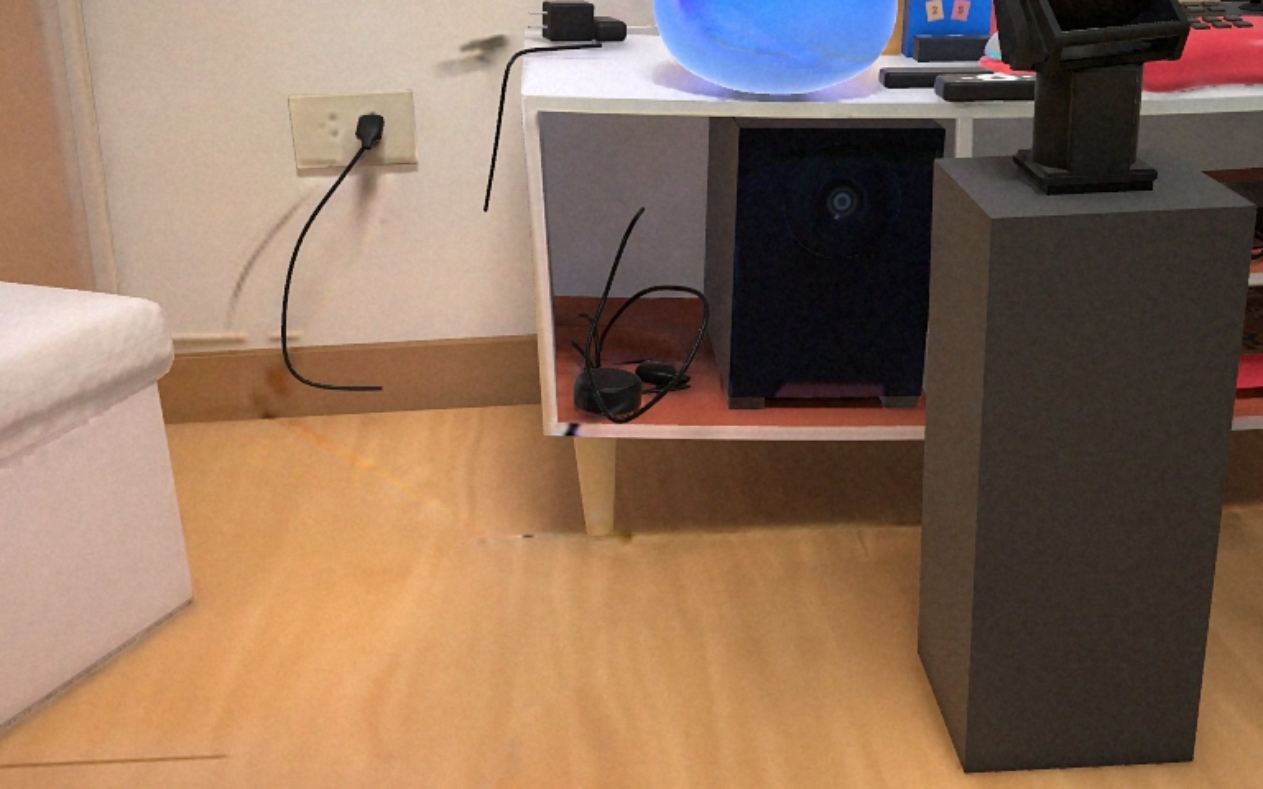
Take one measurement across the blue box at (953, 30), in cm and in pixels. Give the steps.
Real size ≈ 7.1 cm
Endpoints: (902, 29), (989, 31)
Size in pixels = √((989 − 902)² + (31 − 29)²) = 87 px
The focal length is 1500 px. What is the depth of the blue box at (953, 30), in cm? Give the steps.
Distance from the camera = focal length × real size ÷ size in pixels = 1500 × 7.1 ÷ 87 = 122.4 cm
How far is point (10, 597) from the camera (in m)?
0.99
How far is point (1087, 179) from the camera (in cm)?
81.6
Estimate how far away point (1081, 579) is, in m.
0.86
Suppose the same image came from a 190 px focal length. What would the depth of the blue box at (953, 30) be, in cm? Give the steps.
Distance from the camera = focal length × real size ÷ size in pixels = 190 × 7.1 ÷ 87 = 15.5 cm
